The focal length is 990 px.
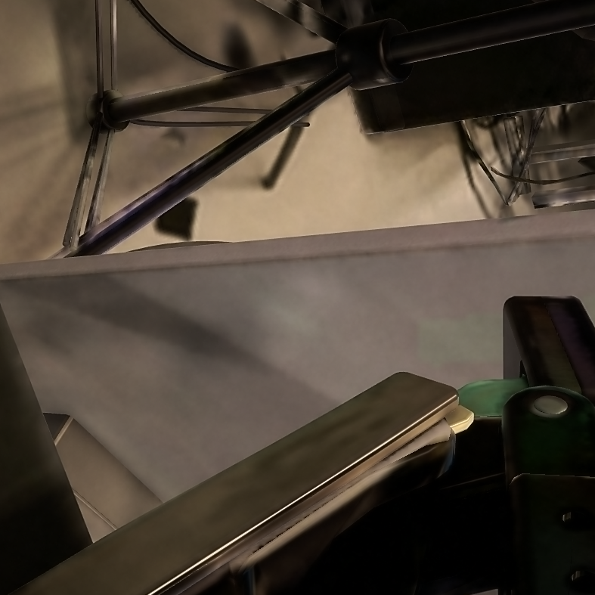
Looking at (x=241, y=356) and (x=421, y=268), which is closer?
(x=421, y=268)

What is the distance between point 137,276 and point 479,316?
112mm

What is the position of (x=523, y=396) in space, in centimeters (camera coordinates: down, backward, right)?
(1.3, -12.8, 2.9)

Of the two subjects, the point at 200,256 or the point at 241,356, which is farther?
the point at 241,356

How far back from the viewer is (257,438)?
0.366m

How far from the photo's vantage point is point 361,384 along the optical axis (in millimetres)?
302

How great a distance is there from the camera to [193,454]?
404 millimetres

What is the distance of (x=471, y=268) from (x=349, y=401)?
0.123 metres

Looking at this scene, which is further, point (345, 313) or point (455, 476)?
point (345, 313)

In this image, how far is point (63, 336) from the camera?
367 millimetres

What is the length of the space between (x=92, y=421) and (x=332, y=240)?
199 millimetres

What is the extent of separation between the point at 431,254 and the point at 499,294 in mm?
19

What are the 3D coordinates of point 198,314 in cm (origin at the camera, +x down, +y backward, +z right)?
(0.5, -31.1, -3.1)

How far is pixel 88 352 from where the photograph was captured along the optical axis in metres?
0.369

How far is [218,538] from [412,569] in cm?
3.5

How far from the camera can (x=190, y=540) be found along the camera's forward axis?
0.096 metres

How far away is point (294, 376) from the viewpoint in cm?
31.6

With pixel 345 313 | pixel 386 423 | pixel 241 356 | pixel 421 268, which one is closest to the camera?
pixel 386 423

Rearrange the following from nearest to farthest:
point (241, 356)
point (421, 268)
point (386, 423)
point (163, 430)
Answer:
1. point (386, 423)
2. point (421, 268)
3. point (241, 356)
4. point (163, 430)

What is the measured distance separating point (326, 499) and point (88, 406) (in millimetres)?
318

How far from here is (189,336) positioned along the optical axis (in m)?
0.325

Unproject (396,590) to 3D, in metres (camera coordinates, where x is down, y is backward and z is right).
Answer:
(0.036, -0.124, 0.012)

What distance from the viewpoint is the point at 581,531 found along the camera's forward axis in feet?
0.311
